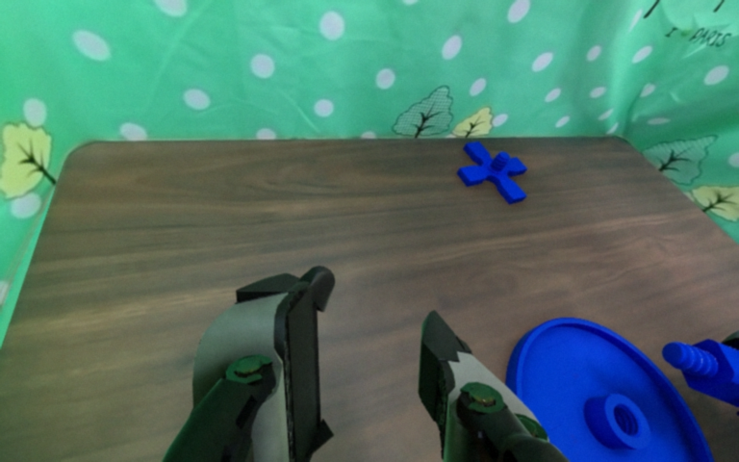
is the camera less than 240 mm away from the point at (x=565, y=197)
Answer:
No.
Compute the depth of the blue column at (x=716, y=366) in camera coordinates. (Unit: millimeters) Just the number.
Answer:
235
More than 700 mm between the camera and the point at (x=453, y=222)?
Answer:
No.
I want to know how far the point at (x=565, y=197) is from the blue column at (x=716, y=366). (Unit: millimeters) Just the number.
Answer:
320
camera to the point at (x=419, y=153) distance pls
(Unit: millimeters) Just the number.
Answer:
489
